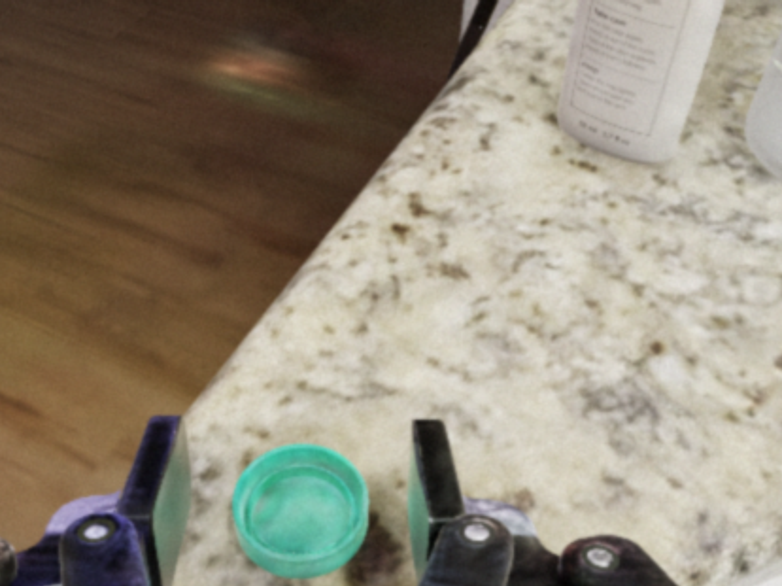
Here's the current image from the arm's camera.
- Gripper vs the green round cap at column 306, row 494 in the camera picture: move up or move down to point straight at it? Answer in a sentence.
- Shift down, then it points at the green round cap at column 306, row 494.
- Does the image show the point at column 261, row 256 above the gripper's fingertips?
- Yep.
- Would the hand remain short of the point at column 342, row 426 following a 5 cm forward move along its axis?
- Nope.
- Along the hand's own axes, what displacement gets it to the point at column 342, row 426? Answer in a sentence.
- Using the gripper's own axes, the move from the fingertips to the point at column 342, row 426 is 1.0 cm to the right, 1.3 cm down and 3.2 cm forward.
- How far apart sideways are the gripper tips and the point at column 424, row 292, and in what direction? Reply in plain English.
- 3.4 cm to the right to line up with the point at column 424, row 292.
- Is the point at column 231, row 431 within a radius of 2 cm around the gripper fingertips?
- Nope.
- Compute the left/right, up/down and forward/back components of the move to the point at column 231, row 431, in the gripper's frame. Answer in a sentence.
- Measured from the fingertips in the tool frame, the point at column 231, row 431 lies 1.8 cm to the left, 1.4 cm down and 3.0 cm forward.
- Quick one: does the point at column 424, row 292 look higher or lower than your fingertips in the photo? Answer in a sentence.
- In the photo, the point at column 424, row 292 appears higher than the fingertips.
